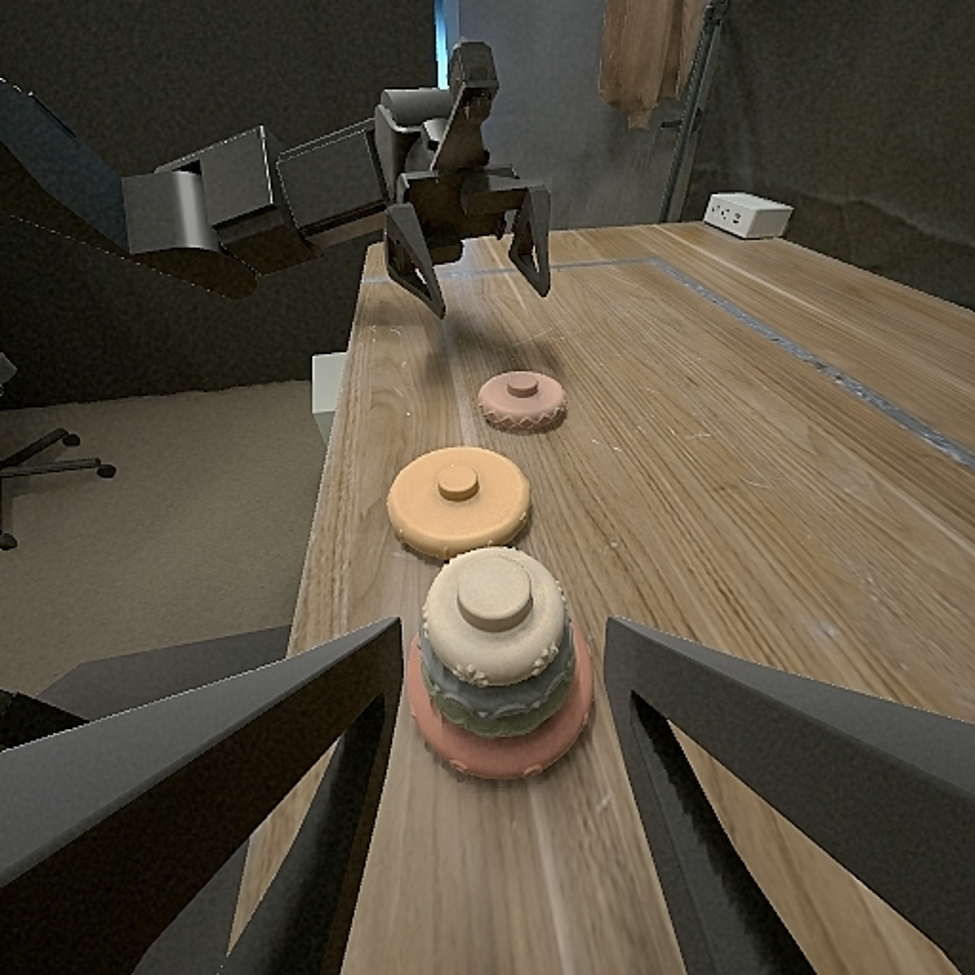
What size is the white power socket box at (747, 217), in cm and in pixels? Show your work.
Physical span ≈ 14.6 cm
Edge pixels: (708, 206), (784, 228)
Apparent span = √((784 - 708)² + (228 - 206)²) = 79 px
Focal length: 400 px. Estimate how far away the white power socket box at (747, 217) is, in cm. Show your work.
Distance from the camera = focal length · physical span / apparent span = 400 · 14.6 / 79 = 73.9 cm
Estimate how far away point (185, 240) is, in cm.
41.3
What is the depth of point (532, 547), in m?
0.245
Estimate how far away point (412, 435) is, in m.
0.329
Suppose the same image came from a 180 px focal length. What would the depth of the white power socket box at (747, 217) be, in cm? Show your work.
Distance from the camera = focal length · physical span / apparent span = 180 · 14.6 / 79 = 33.3 cm
